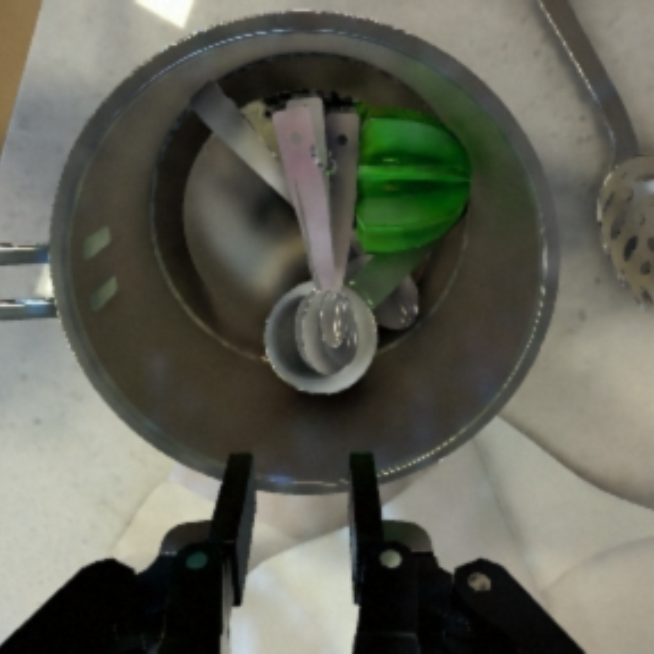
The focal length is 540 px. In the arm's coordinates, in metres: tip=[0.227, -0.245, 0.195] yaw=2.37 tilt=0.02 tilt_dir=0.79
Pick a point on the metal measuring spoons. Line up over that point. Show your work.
Metal measuring spoons: at (309, 146)
Spot straight below the gripper: (308, 323)
Gap right in the picture ≈ 0.001 m
Gap up in the picture ≈ 0.086 m
Picture right, in the arm's axes = (cos(yaw), sin(yaw)) = (cos(2.37), sin(2.37)) = (-0.717, 0.697)
Picture up, in the arm's axes = (-sin(yaw), cos(yaw)) = (-0.697, -0.717)
Move = gap right × picture right + gap up × picture up = 0.001 × (-0.717, 0.697) + 0.086 × (-0.697, -0.717) = (-0.061, -0.061) m
Goal = tip + move = (0.227, -0.245) + (-0.061, -0.061) = (0.166, -0.306) m
Length of the move = √((-0.061)² + (-0.061)²) = 0.086 m
Already lined up (within 0.02 m)? 0.086 ≥ 0.02, so no
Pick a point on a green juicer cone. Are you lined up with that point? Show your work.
Green juicer cone: at (418, 146)
Spot straight below the gripper: (308, 323)
Gap right in the picture ≈ 0.046 m
Gap up in the picture ≈ 0.087 m
Picture right, in the arm's axes = (cos(yaw), sin(yaw)) = (cos(2.37), sin(2.37)) = (-0.717, 0.697)
Picture up, in the arm's axes = (-sin(yaw), cos(yaw)) = (-0.697, -0.717)
Move = gap right × picture right + gap up × picture up = 0.046 × (-0.717, 0.697) + 0.087 × (-0.697, -0.717) = (-0.094, -0.030) m
Goal = tip + move = (0.227, -0.245) + (-0.094, -0.030) = (0.133, -0.275) m
Length of the move = √((-0.094)² + (-0.030)²) = 0.099 m
Lined up (within 0.02 m)? 0.099 ≥ 0.02, so no
